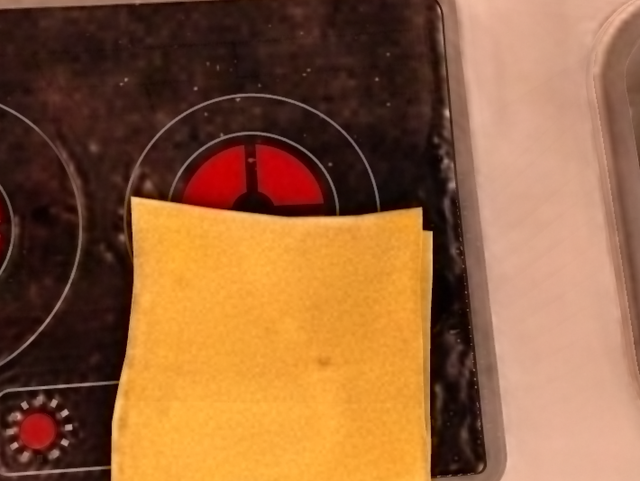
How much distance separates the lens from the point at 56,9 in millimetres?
299

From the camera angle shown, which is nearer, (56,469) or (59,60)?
(56,469)

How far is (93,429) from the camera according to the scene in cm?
26.4

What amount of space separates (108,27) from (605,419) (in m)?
0.233

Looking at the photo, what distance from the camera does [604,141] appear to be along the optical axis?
0.295 m

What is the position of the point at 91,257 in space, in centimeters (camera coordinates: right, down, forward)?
(-8.1, 0.6, 27.8)

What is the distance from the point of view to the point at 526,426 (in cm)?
27.3

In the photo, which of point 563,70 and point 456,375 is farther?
point 563,70

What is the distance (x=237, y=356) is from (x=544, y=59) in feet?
0.542

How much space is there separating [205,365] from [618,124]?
0.177 meters

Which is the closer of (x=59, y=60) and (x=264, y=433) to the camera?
(x=264, y=433)

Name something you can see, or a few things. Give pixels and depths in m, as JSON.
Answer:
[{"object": "yellow cloth", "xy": [279, 405], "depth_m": 0.259}]

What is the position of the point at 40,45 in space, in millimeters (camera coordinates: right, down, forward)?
(-104, -72, 295)

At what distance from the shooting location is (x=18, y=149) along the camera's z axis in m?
0.286

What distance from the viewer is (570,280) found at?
286mm

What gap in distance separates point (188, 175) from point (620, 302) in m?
0.165

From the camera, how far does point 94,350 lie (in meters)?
0.270

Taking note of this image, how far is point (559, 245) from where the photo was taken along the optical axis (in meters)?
0.289
